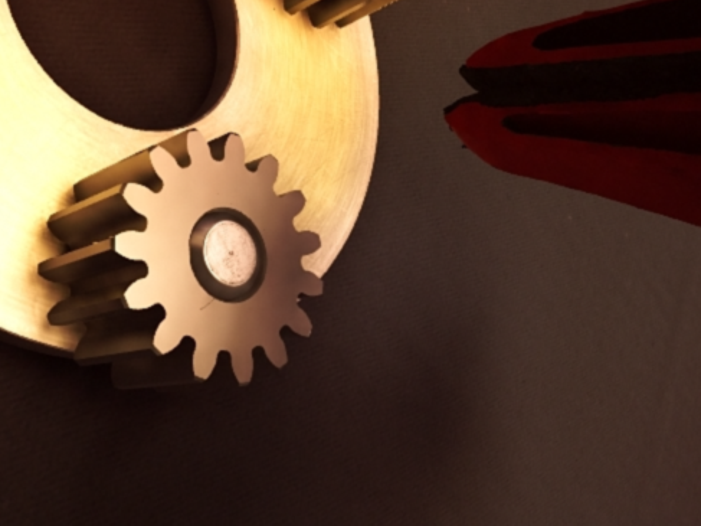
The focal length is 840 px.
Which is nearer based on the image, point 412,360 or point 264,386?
point 264,386

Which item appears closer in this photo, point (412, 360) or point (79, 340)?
point (79, 340)

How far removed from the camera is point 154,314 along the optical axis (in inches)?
5.06

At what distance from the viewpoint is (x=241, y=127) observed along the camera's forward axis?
0.577 ft

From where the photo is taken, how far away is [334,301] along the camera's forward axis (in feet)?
0.650

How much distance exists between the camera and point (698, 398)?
32.6 cm

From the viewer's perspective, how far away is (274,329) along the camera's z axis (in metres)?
0.141

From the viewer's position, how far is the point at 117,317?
0.136 meters

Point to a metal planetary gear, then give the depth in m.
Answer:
(108,274), 0.133 m

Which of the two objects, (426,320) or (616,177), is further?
(426,320)

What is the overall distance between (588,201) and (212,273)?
0.188 meters

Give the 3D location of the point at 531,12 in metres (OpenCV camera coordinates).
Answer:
(0.060, -0.083, 0.283)

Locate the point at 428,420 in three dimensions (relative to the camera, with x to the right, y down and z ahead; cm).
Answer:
(2.0, 4.0, 21.5)

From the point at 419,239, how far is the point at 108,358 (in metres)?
0.109

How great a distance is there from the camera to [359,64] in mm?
205

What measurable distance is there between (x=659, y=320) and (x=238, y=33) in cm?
20.4

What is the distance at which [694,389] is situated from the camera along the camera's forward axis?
12.79 inches

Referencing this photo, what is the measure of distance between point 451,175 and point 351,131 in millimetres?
48
